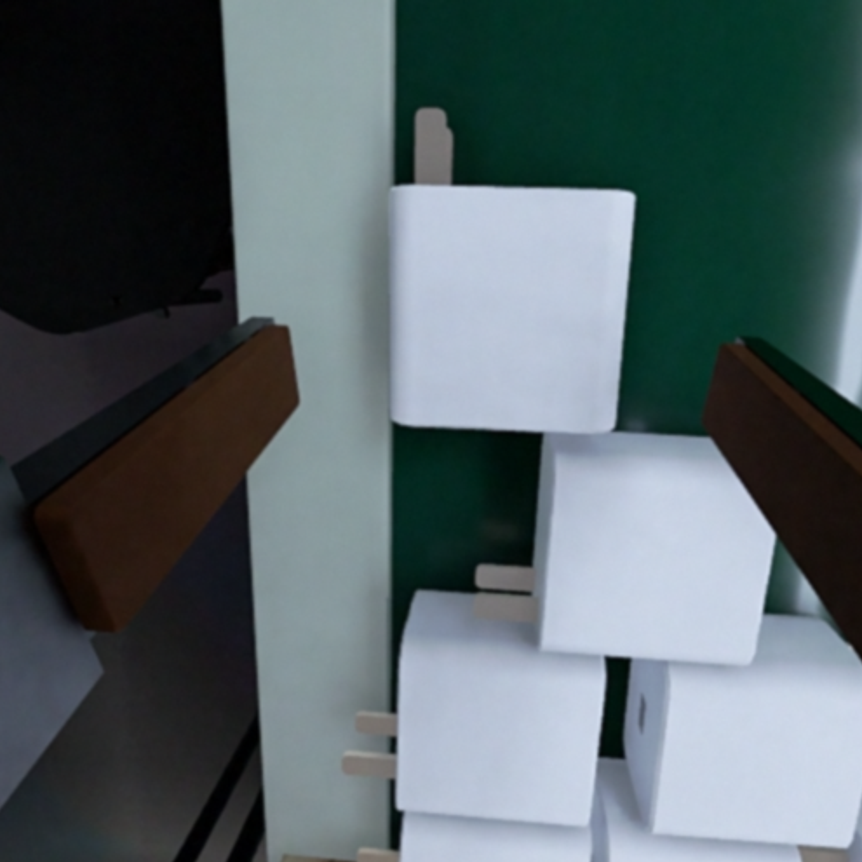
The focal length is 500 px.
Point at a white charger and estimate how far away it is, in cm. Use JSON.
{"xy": [542, 274], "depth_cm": 10.1}
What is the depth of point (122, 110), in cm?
48.7
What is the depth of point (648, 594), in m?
0.113
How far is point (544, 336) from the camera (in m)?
0.103
